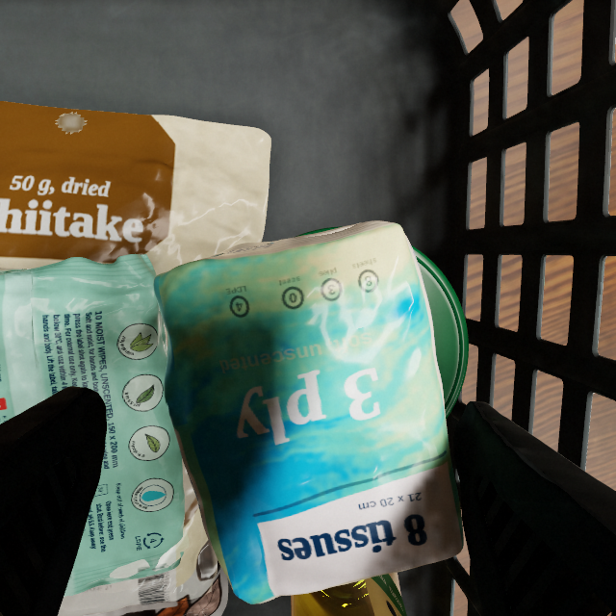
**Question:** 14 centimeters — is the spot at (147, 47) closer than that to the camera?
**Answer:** nope

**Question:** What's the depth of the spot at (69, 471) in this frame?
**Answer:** It's roughly 0.082 meters from the lens.

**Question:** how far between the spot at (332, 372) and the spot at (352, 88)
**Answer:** Looks like 0.148 meters.

